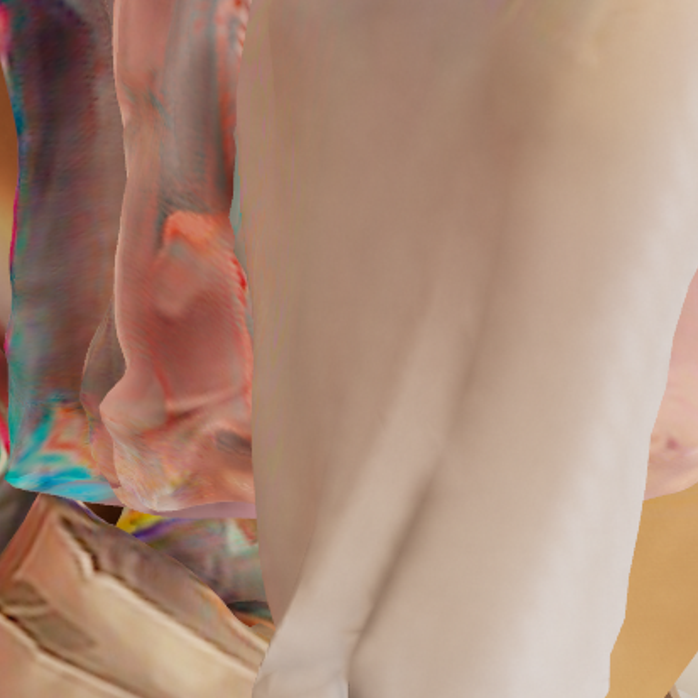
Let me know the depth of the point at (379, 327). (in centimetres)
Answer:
~11.0 centimetres.
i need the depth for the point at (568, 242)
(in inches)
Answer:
~3.6 inches.
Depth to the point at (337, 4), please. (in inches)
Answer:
~5.1 inches.
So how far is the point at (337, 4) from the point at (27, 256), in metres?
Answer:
~0.228 metres.
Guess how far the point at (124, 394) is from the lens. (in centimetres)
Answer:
~28.1 centimetres.
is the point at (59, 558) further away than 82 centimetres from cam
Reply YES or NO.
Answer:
NO.
